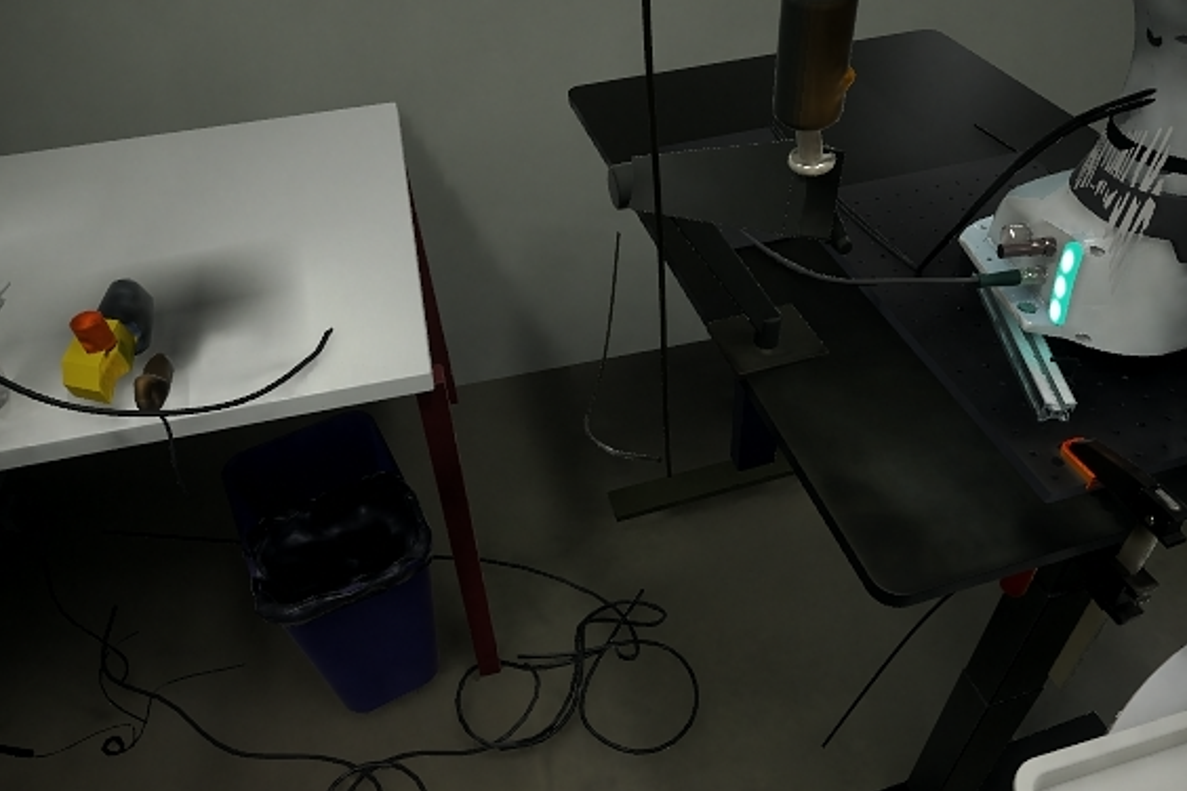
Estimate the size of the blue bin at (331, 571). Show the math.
Actual size ≈ 48.9 cm
Edge pixels: (290, 433), (392, 700)
Apparent size = √((392 - 290)² + (700 - 433)²) = 286 px
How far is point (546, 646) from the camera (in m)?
1.560
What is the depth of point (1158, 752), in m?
0.655
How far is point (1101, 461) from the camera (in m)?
0.641
